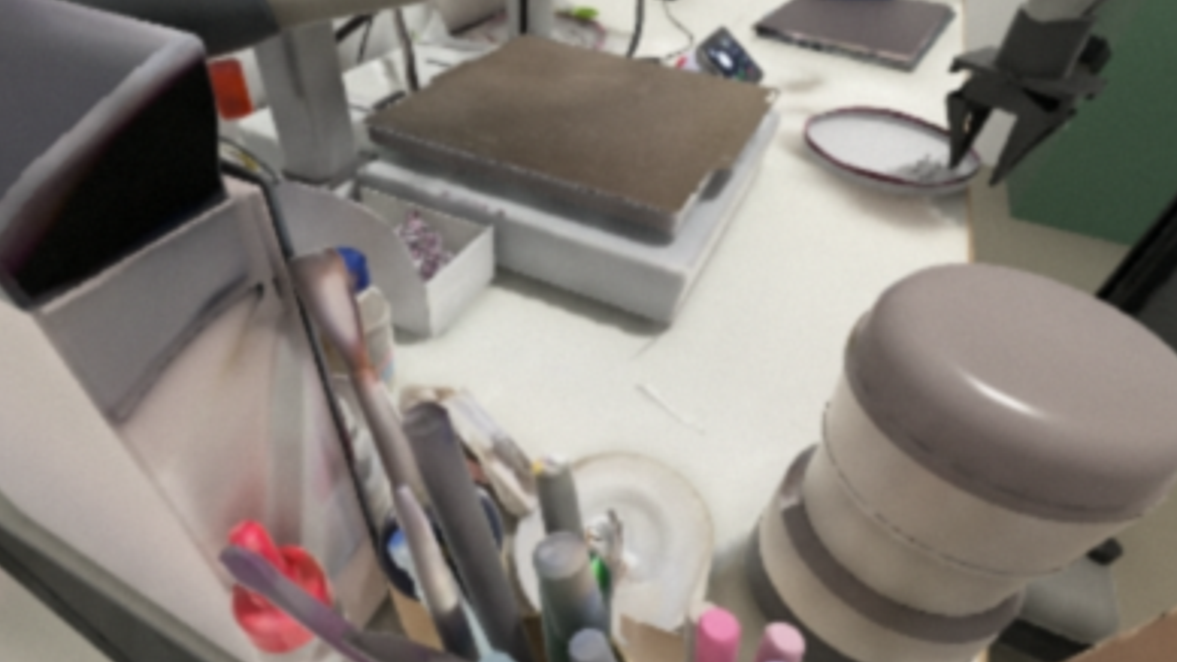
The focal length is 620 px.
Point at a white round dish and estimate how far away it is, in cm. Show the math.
Pixel: (860, 158)
Edges: (805, 123), (973, 179)
Size in the image = sqrt((973 - 805)^2 + (179 - 123)^2) = 177 px
Physical size: about 18.4 cm
Distance = focal length * physical size / size in the image = 620 * 18.4 / 177 = 64.5 cm
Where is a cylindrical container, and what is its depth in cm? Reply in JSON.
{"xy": [851, 584], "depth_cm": 24.3}
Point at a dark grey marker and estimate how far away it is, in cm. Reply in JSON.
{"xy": [500, 618], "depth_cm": 18.2}
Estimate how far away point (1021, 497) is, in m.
0.177
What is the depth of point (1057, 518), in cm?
17.8
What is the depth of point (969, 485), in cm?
18.3
